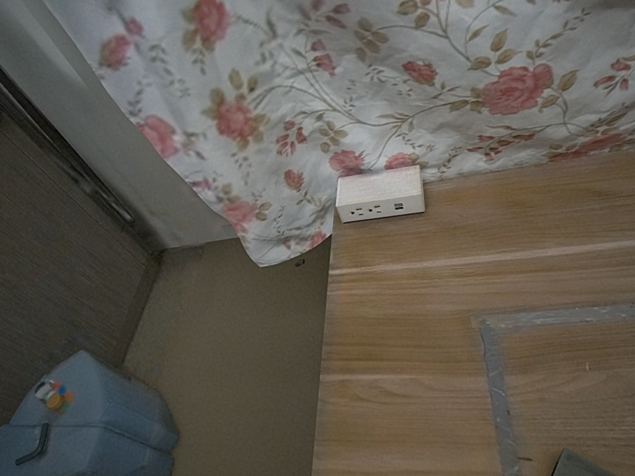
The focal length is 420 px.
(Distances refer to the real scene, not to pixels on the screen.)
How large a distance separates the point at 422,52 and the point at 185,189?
1518 mm

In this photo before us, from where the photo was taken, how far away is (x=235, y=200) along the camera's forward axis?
2.187 feet

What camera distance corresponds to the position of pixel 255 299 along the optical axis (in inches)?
70.72

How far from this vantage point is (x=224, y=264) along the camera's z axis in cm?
198.1

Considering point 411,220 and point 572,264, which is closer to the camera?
point 572,264

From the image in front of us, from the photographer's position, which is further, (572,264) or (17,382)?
(17,382)

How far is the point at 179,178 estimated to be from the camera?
179.8 centimetres

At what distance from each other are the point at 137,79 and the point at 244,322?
1317 mm

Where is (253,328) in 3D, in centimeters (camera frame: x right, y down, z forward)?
(-25.9, 36.8, 170.5)

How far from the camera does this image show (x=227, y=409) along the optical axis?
4.981 feet

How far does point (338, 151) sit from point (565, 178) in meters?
0.354

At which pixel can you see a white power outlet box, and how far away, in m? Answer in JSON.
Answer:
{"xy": [390, 200], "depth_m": 0.669}

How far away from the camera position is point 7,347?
4.661ft

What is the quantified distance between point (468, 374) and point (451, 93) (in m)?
0.359

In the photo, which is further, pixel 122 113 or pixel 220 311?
pixel 220 311

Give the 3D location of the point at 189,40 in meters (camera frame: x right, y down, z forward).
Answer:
(-0.152, -0.235, 0.497)

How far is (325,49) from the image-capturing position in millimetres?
546

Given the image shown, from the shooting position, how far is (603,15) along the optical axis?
0.461 m
